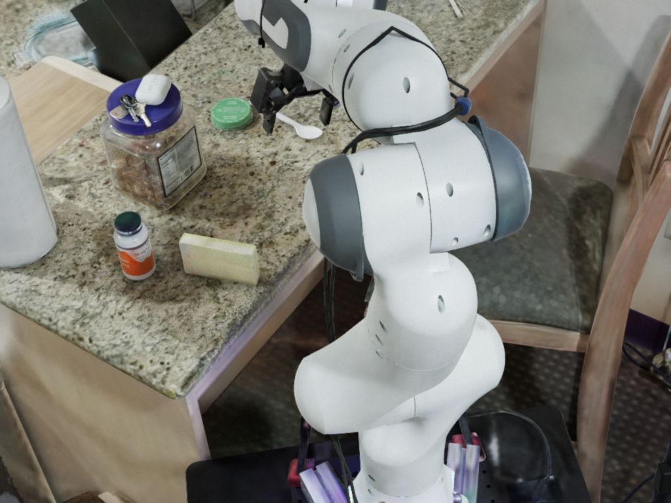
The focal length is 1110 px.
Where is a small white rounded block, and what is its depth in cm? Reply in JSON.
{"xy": [159, 84], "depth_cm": 168.8}
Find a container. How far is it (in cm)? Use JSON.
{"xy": [162, 171], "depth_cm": 171.6}
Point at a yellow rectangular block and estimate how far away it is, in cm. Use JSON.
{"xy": [240, 257], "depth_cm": 162.2}
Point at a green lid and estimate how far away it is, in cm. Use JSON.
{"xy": [225, 112], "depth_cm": 191.6}
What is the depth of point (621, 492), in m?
2.49
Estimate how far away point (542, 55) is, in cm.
236.7
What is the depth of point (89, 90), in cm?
214.5
